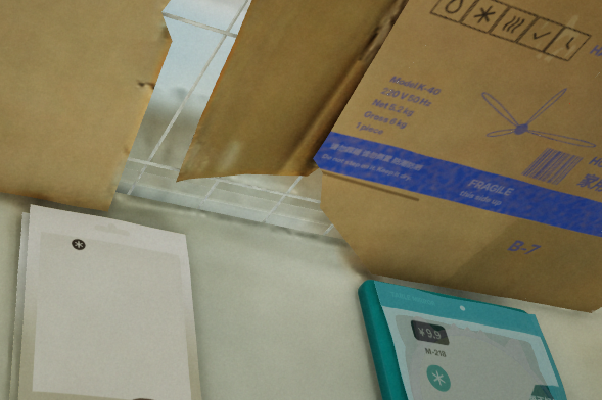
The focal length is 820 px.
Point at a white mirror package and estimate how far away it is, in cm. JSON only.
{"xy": [92, 378], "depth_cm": 50.8}
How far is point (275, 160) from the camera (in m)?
0.61
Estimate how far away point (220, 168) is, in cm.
61.4
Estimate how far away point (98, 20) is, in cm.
48.6
